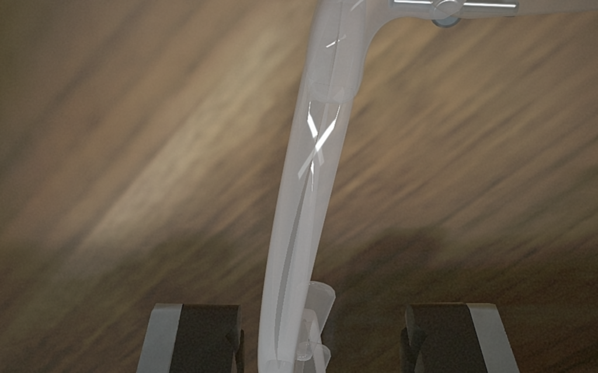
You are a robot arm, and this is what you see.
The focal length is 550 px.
Relative to the camera, pixel [101, 158] sits at a depth of 0.105 m.
Relative to the camera, pixel [350, 206] sits at a depth of 0.113 m.
Relative to the camera, pixel [479, 271] sits at a depth of 0.127 m.
Relative to the camera, pixel [427, 207] sits at a depth of 0.113 m.
Relative to the camera, pixel [192, 318] sits at a depth of 0.091 m.
